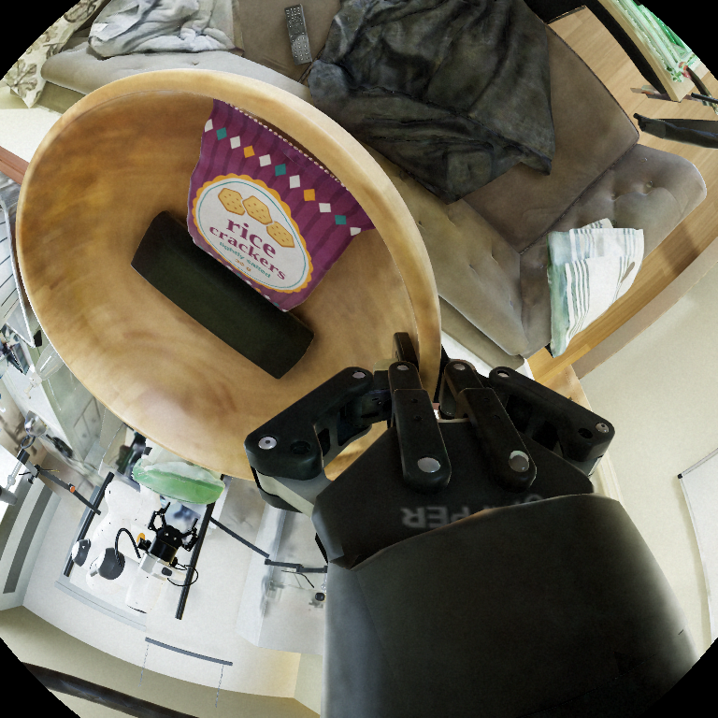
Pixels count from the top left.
What's the range from the camera to the striped towel located at [576, 295]?
1) 60 centimetres
2) 37 centimetres
3) 22 centimetres
1

which is deeper the remote located at [297, 43] or the packet located at [235, 176]
1) the packet
2) the remote
2

Depth of the surface at [424, 639] from the viewer? Round it.
3 centimetres

Tell me the distance from the camera to the surface at [354, 133].
1) 474 centimetres
2) 58 centimetres
3) 236 centimetres
4) 117 centimetres
2

